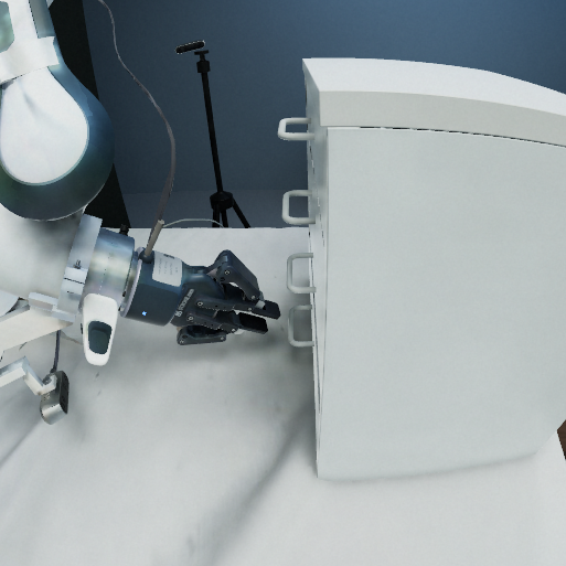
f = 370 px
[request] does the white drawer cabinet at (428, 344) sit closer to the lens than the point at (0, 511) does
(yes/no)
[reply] yes
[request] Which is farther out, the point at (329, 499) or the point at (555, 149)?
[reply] the point at (329, 499)
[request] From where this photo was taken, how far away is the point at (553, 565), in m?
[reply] around 0.215 m
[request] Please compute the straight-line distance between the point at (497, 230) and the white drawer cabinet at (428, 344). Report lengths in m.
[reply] around 0.082 m
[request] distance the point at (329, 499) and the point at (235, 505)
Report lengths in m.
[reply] around 0.093 m
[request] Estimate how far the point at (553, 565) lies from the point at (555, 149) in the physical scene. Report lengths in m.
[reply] around 0.377 m
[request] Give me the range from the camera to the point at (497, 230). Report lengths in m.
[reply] around 0.162 m
